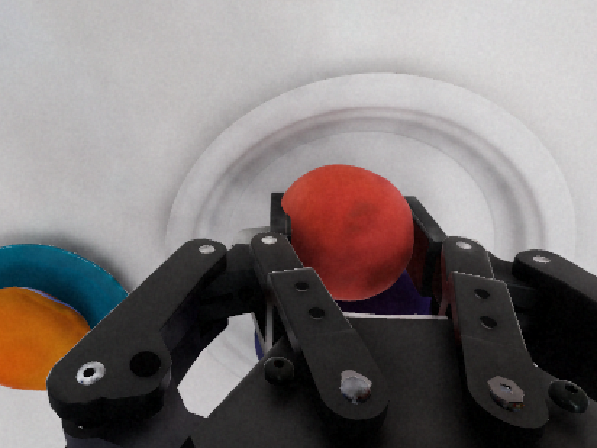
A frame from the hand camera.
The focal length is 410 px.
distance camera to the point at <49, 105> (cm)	16.8
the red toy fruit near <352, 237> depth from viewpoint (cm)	13.2
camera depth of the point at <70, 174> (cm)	18.5
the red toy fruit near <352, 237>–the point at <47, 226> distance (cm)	16.1
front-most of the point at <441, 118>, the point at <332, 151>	point at <441, 118>
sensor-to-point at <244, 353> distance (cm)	21.8
